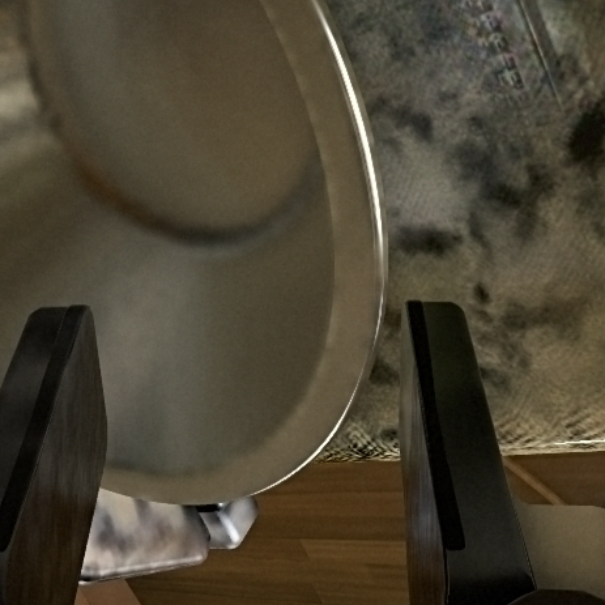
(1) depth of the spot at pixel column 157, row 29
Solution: 18.0 centimeters
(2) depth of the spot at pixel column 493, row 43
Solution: 14.8 centimeters
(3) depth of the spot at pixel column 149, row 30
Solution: 18.2 centimeters
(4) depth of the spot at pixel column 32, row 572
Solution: 7.7 centimeters
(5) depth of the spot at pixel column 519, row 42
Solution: 14.5 centimeters
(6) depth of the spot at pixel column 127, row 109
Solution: 19.6 centimeters
